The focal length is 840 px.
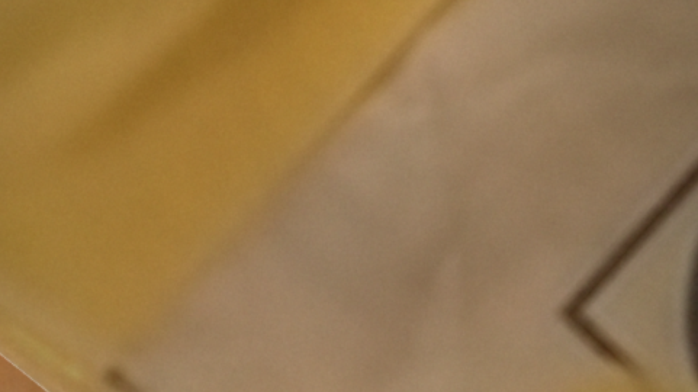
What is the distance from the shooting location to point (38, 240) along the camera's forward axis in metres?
0.084

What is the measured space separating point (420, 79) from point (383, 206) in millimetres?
14

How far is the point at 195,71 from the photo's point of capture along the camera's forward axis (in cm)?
8.1

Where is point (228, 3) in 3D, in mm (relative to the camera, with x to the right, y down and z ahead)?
(-11, -18, 80)

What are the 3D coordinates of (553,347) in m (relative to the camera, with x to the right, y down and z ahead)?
(0.023, 0.017, 0.096)

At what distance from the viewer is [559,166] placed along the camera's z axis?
0.093 metres

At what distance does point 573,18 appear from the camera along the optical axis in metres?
0.090

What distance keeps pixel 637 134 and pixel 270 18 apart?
0.043 metres

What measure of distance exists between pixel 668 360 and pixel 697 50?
36 millimetres

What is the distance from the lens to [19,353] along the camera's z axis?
8.7 centimetres

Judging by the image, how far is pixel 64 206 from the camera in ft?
0.274

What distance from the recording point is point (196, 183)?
0.278 feet

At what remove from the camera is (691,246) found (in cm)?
9.7

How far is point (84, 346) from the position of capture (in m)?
0.087

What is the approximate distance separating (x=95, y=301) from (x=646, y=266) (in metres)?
0.061

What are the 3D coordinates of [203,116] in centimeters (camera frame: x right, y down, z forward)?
(-1.4, -0.8, 8.3)
